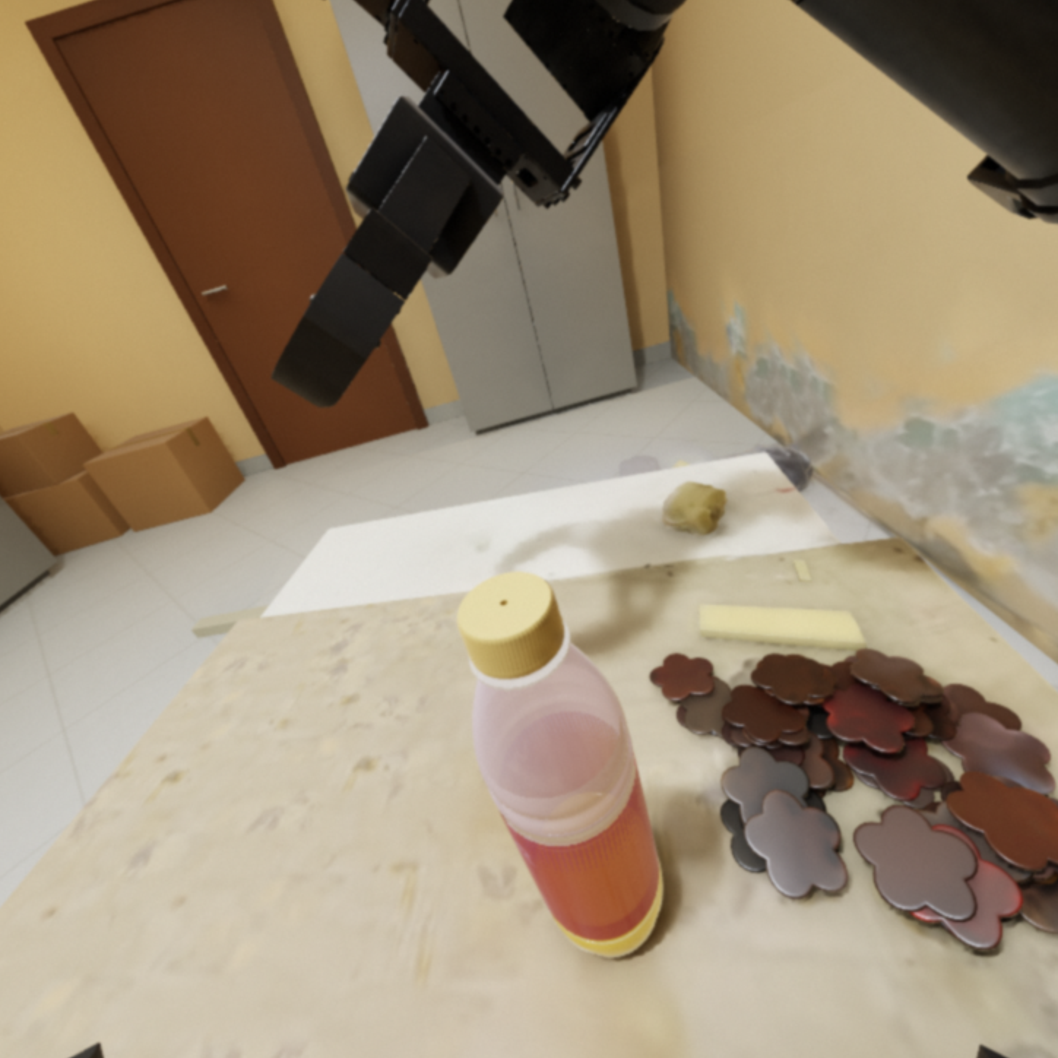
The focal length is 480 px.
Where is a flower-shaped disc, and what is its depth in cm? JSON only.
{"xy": [738, 779], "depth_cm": 24.6}
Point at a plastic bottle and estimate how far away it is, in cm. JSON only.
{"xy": [586, 865], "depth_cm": 16.3}
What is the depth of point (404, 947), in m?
0.23
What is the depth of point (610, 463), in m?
1.92
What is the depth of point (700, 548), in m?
0.42
